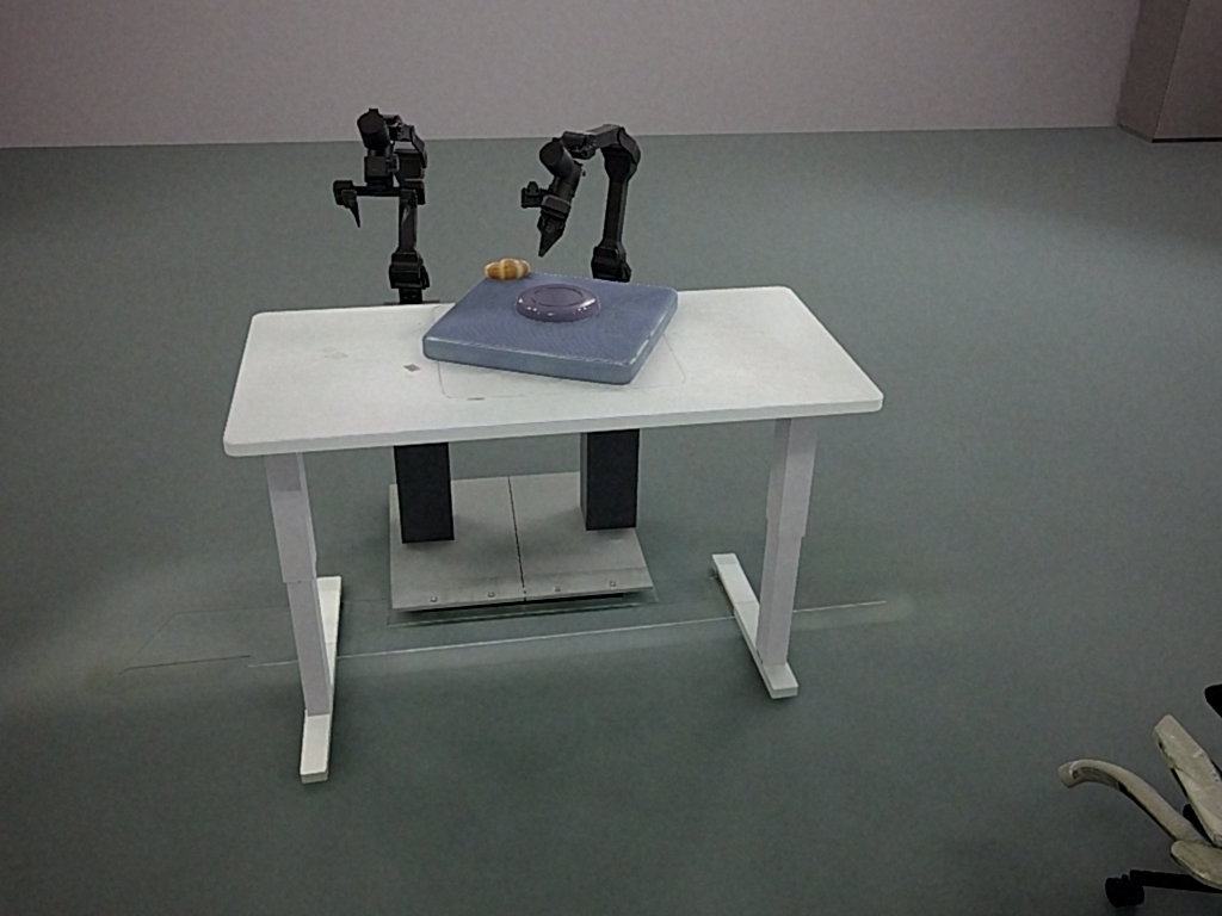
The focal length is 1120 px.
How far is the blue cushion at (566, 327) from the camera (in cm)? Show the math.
Actual size: about 45.3 cm
Opposite edges: (443, 313), (659, 338)
Size in the image = sqrt((659 - 443)^2 + (338 - 313)^2) = 217 px
Distance = focal length * actual size / size in the image = 1120 * 45.3 / 217 = 233.8 cm
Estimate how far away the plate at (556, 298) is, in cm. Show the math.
Actual size: about 17.3 cm
Opposite edges: (515, 303), (598, 303)
Size in the image = 598 - 515 = 83 px
Distance = focal length * actual size / size in the image = 1120 * 17.3 / 83 = 233.4 cm
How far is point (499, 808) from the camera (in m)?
2.264
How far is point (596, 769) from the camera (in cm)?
236.0
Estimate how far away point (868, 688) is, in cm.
259.7
